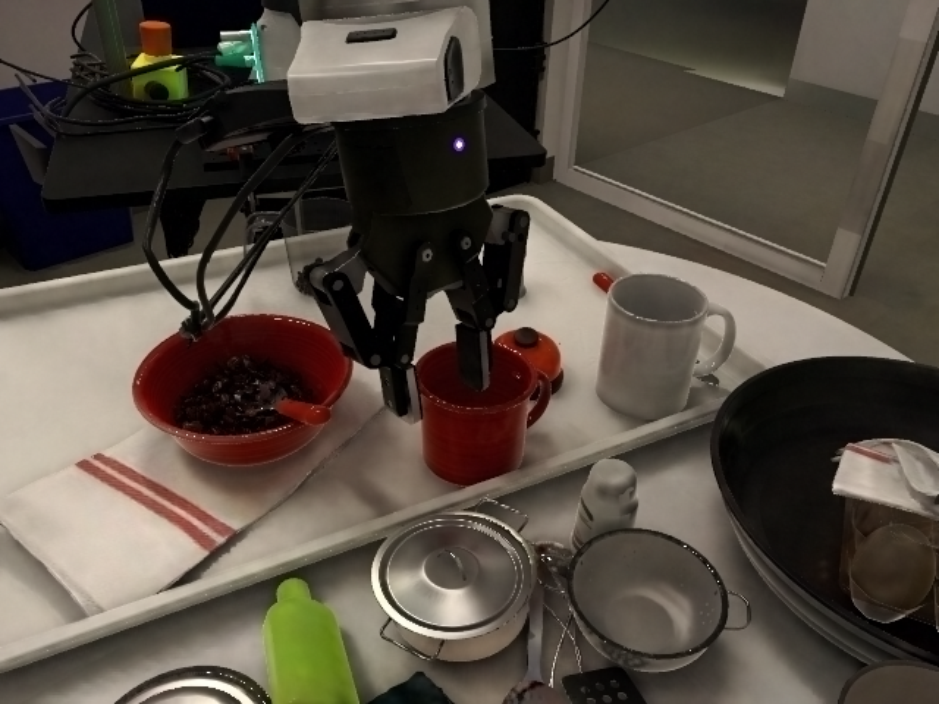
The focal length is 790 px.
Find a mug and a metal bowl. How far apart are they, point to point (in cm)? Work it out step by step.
Mug: at (652, 363), depth ~ 63.7 cm
Metal bowl: at (649, 574), depth ~ 52.2 cm
Offset in the image plane ~ 14.0 cm
Depth offset = 63.7 - 52.2 = 11.5 cm
Distance = sqrt(offset in the image plane**2 + depth offset**2) = sqrt(14.0**2 + 11.5**2) = 18.1 cm
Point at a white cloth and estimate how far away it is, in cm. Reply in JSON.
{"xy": [908, 473], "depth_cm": 49.0}
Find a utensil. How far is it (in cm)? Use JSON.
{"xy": [580, 682], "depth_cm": 46.4}
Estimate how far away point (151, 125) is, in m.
1.070
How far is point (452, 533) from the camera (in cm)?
51.5
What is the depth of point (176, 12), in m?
1.355
